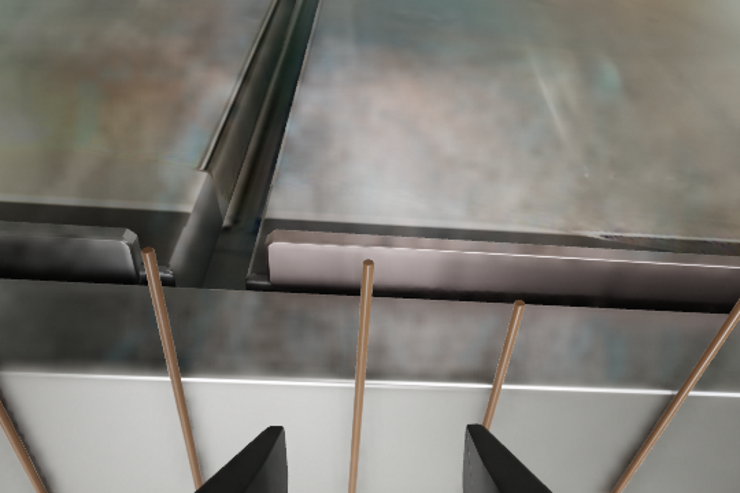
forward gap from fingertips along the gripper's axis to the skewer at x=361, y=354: 61mm
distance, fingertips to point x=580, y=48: 407mm
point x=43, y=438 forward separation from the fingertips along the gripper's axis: 76mm
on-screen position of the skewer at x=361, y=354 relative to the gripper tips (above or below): Above
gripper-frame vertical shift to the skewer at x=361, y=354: 17mm down
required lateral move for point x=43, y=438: Left
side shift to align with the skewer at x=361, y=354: 6mm to the left
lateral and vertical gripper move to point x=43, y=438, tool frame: 113mm to the left, 57mm down
